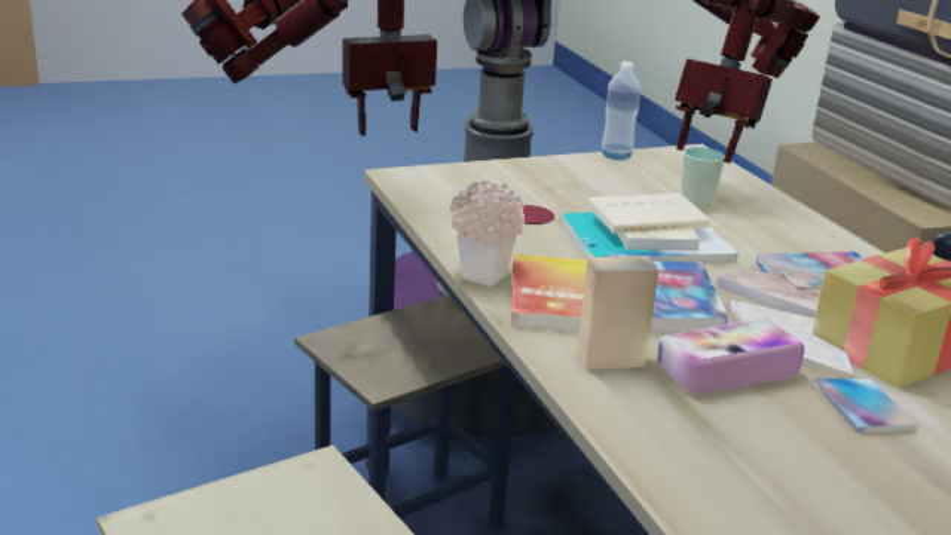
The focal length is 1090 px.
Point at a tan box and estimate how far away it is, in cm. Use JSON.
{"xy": [602, 330], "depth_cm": 150.4}
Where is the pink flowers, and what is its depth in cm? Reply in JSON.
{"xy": [491, 216], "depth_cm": 167.5}
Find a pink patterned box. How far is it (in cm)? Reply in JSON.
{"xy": [733, 354], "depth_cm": 148.0}
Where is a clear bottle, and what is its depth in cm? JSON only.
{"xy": [621, 122], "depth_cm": 230.3}
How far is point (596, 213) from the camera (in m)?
1.937
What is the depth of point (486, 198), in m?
1.683
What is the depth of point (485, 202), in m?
1.691
